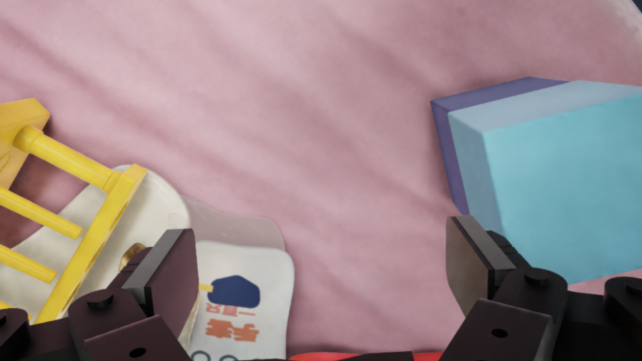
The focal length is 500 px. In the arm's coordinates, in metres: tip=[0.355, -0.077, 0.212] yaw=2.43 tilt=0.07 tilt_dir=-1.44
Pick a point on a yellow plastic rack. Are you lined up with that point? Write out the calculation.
Yellow plastic rack: pixel (23, 133)
Spot straight below the gripper: (336, 142)
Error right in the image: about -0.186 m
Error up in the image: about 0.018 m
Image right, in the arm's axes = (cos(yaw), sin(yaw)) = (cos(2.43), sin(2.43)) = (-0.757, 0.653)
Image up, in the arm's axes = (-sin(yaw), cos(yaw)) = (-0.653, -0.757)
Move = error right * image right + error up * image up = -0.186 * (-0.757, 0.653) + 0.018 * (-0.653, -0.757) = (0.129, -0.135) m
New position = tip + move = (0.355, -0.077) + (0.129, -0.135) = (0.484, -0.212) m
Length of the move = sqrt(0.129^2 + (-0.135)^2) = 0.187 m
Lined up (within 0.02 m)? 0.187 >= 0.02, so no
